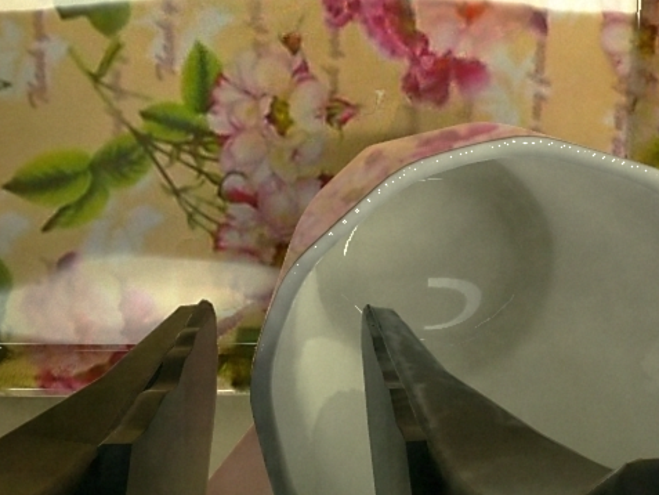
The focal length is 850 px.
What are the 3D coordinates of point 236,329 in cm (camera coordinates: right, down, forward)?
(-2.7, 2.4, 24.8)

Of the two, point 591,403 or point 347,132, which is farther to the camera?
point 347,132

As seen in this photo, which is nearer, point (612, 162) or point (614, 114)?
point (612, 162)

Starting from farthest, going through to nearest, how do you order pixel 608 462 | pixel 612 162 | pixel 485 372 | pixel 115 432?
pixel 485 372
pixel 608 462
pixel 612 162
pixel 115 432

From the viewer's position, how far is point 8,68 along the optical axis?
9.15 inches

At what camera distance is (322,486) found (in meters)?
0.153

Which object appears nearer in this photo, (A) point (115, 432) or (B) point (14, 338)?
(A) point (115, 432)

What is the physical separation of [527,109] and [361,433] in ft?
0.341

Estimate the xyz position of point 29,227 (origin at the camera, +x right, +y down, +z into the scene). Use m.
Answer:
(-0.084, -0.006, 0.241)

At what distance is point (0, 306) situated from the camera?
0.245 meters

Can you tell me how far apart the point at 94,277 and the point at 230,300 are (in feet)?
0.128

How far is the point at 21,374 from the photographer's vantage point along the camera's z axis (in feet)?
0.790

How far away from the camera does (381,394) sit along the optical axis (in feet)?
0.374

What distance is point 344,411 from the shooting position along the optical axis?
0.193 meters

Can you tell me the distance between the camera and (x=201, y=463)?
0.429 ft

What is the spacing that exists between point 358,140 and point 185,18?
5.7 cm

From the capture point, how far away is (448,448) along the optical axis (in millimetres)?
83

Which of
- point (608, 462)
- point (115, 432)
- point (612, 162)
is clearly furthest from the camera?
point (608, 462)

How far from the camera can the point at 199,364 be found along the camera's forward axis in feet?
0.424

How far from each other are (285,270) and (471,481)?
0.065 m

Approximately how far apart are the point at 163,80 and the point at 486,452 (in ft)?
0.577

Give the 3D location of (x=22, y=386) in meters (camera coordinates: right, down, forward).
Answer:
(-0.085, 0.039, 0.237)
